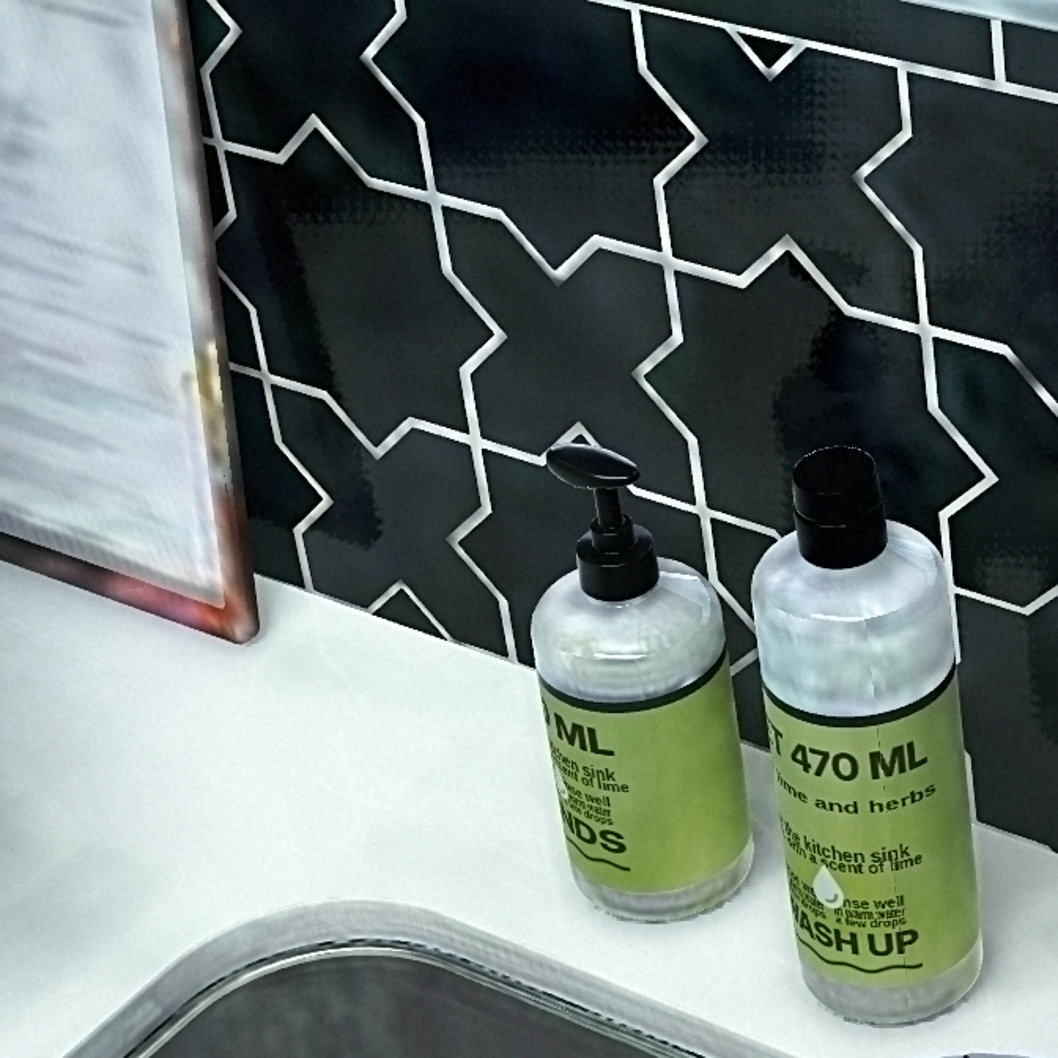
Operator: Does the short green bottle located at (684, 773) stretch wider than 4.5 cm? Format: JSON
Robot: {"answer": true}
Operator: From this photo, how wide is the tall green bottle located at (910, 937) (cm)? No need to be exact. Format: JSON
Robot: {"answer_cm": 6}
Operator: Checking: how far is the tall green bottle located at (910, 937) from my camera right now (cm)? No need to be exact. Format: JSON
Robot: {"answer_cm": 130}
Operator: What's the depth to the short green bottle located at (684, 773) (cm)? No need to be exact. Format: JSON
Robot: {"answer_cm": 135}
